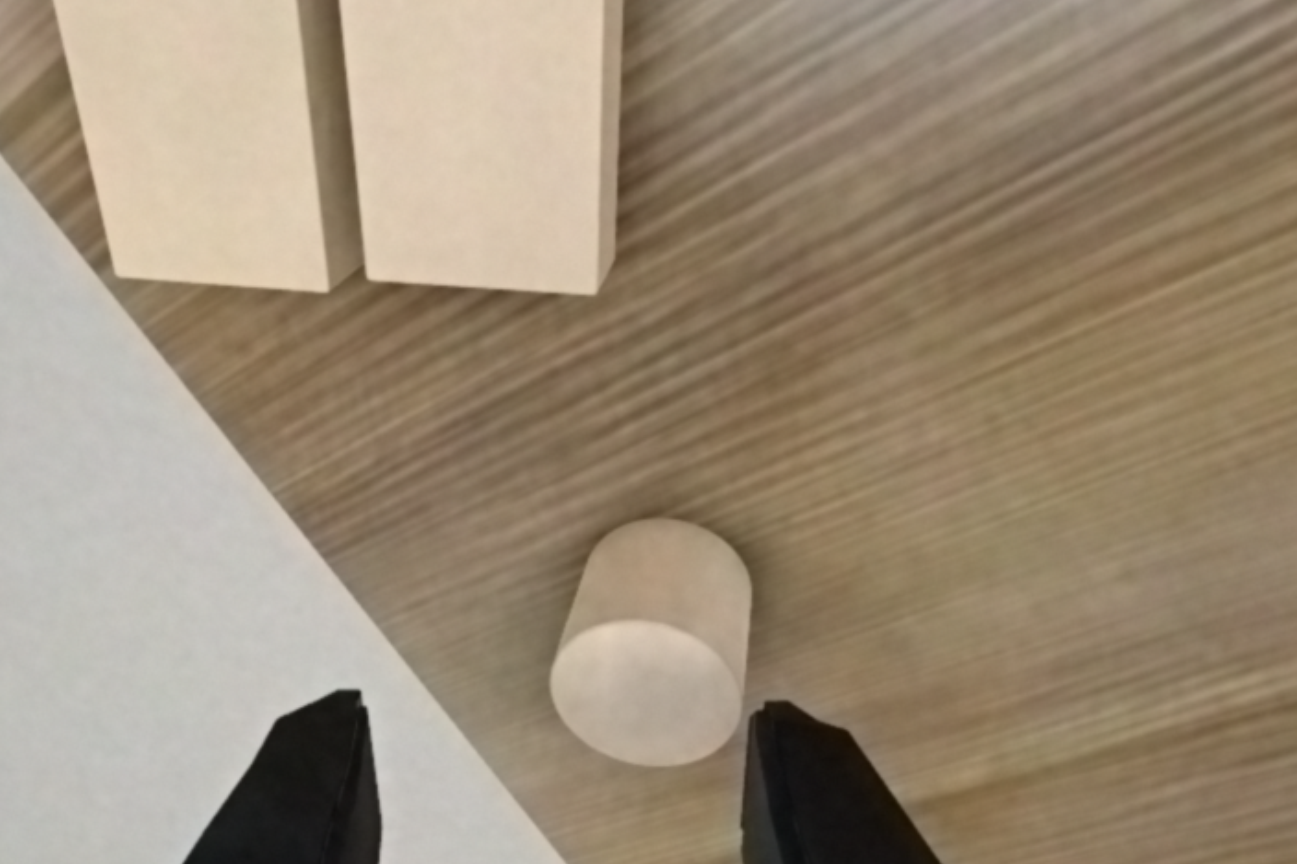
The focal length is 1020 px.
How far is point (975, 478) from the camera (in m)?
0.16
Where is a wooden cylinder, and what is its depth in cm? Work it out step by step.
Pixel: (673, 699)
Opposite edges: (638, 764), (663, 517)
Size in the image = √((663 - 638)² + (764 - 517)²) = 248 px
Real size ≈ 4.0 cm
Depth = focal length × real size / size in the image = 1020 × 4.0 / 248 = 16.5 cm
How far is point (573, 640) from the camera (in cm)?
15.0
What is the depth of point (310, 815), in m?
0.11
